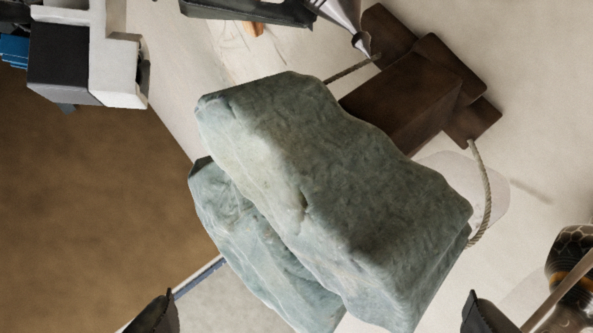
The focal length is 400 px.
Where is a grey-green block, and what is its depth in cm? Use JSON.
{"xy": [387, 239], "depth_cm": 29.0}
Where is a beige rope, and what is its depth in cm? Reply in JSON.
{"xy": [473, 148], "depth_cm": 44.1}
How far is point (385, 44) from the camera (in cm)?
47.0
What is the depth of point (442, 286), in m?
0.784
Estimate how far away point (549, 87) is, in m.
0.371
